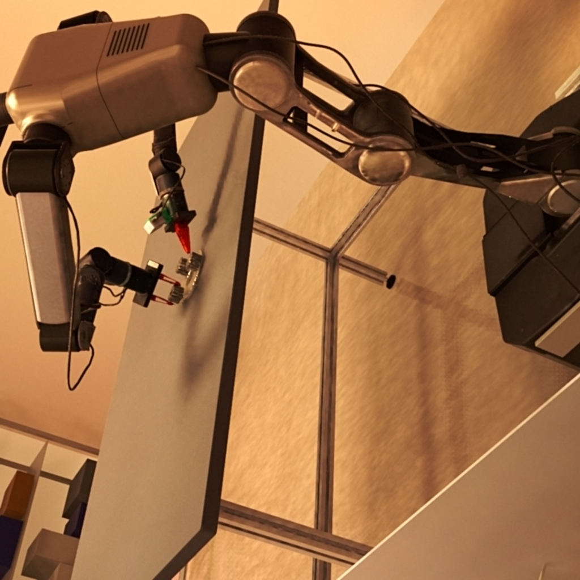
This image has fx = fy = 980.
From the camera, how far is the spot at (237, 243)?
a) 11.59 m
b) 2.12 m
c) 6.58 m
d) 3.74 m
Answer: b) 2.12 m
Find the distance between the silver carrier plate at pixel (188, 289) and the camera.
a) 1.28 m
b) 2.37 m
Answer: b) 2.37 m
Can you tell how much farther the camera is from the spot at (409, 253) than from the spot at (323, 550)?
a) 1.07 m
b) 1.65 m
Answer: b) 1.65 m
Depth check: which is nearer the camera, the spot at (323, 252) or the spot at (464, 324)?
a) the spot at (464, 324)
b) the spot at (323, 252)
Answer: a) the spot at (464, 324)
